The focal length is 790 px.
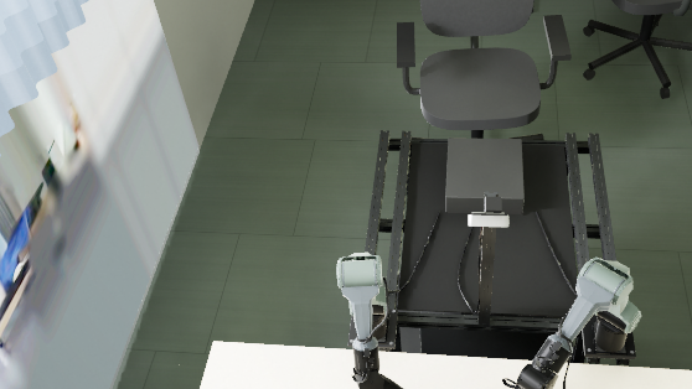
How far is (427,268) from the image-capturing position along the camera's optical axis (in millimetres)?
2259

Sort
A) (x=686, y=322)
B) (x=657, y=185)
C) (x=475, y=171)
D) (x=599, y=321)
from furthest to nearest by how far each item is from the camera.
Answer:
1. (x=657, y=185)
2. (x=686, y=322)
3. (x=475, y=171)
4. (x=599, y=321)

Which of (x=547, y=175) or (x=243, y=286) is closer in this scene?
(x=547, y=175)

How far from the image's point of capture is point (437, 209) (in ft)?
7.899

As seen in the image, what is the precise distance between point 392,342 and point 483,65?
1603 mm

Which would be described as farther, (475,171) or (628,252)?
(628,252)

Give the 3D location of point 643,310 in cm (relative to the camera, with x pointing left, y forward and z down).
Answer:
(-111.6, 295.8, 43.6)

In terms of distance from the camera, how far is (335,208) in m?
3.461

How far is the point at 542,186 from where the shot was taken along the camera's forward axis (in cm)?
243.4

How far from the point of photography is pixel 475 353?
246.6cm

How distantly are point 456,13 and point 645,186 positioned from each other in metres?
1.102

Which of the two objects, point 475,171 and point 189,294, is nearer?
point 475,171

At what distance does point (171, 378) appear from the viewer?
2.948m

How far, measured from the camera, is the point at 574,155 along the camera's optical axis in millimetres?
2480

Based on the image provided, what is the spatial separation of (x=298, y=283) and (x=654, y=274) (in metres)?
1.400

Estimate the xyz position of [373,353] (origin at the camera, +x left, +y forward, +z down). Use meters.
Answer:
(-0.062, 1.748, 0.352)

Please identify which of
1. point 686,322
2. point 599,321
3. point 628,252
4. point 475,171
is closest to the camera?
point 599,321

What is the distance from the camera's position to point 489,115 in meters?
3.068

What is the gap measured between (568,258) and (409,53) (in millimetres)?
1140

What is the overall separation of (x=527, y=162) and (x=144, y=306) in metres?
1.639

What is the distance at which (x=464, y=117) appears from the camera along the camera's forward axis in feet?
10.093

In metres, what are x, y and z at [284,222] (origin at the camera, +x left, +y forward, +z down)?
(0.265, 3.433, 0.121)

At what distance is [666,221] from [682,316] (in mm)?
473
